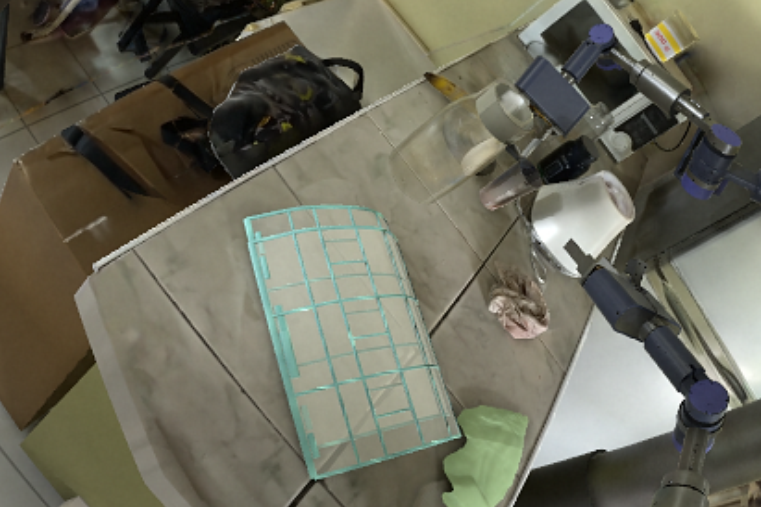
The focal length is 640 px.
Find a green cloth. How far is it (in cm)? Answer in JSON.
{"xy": [504, 441], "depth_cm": 89.0}
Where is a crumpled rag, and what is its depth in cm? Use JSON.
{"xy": [532, 315], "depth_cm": 105.4}
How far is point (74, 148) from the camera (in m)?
1.019
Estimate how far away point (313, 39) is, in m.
1.802
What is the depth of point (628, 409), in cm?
163.9
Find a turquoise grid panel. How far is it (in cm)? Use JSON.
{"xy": [356, 276], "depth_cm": 81.3}
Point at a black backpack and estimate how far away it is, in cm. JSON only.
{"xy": [293, 113], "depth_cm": 118.0}
